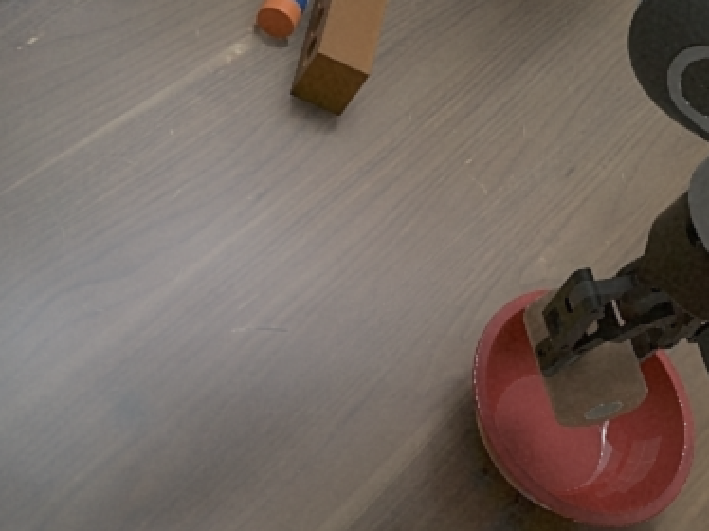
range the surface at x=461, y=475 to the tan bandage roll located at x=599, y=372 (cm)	13.1
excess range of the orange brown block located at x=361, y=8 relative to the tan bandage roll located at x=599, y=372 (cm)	16.4
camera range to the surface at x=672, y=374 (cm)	102.0
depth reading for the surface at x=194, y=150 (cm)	101.2
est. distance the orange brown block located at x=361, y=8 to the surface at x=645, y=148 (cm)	27.3
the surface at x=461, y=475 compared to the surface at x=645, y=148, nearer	surface at x=461, y=475
